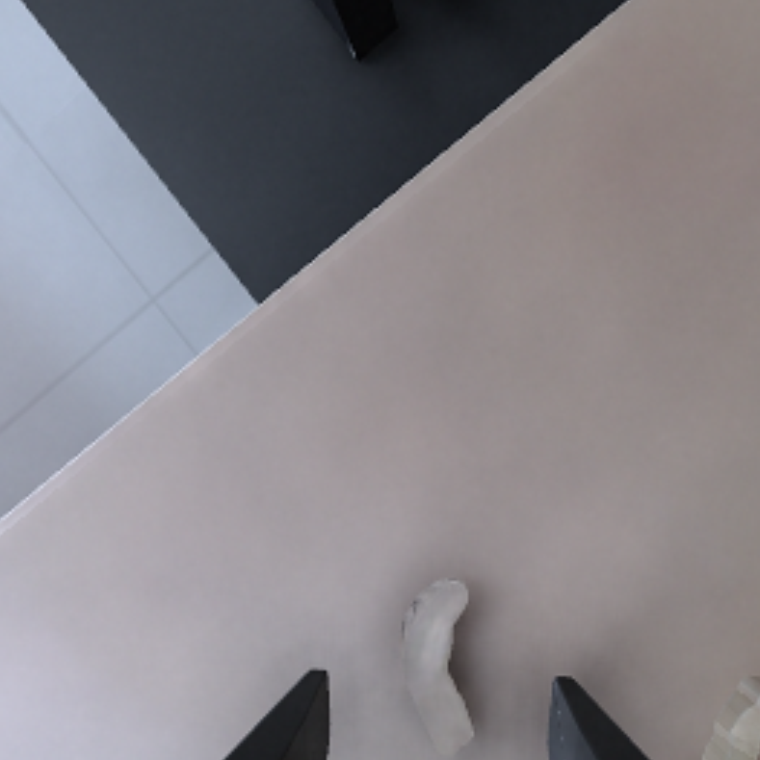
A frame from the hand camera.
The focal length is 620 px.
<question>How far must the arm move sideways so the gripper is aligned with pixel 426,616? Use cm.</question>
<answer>Left: 0.2 cm.</answer>
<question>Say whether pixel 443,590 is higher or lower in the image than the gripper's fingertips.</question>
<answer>Higher.</answer>
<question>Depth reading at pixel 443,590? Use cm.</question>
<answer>10.5 cm.</answer>
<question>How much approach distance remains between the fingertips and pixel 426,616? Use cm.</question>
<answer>0.6 cm.</answer>
